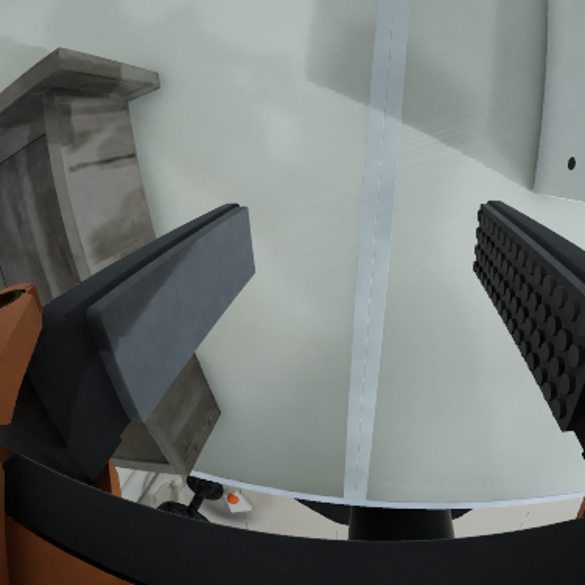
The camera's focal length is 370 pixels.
<question>What's the depth to pixel (125, 105)? Report lengths in centimetres. No need to be exact. Leave out the unit.</question>
<answer>24</answer>
<question>So which is further, pixel (122, 338) or pixel (72, 69)?</question>
<answer>pixel (72, 69)</answer>
<question>Please report the distance between the lens and pixel (10, 266). Report lengths in centimetres. No need to be exact. Leave out the unit.</question>
<answer>32</answer>
<question>Length of the straight line joining pixel (213, 221) and pixel (125, 105)? Report lengths in centimetres. No need to be exact. Leave out the unit.</question>
<answer>23</answer>
<question>checking depth order, pixel (100, 92) or pixel (213, 221) nearer the camera?</question>
<answer>pixel (213, 221)</answer>
<question>Estimate depth: pixel (162, 411). Report lengths in centimetres. No need to be exact. Leave out the unit.</question>
<answer>26</answer>
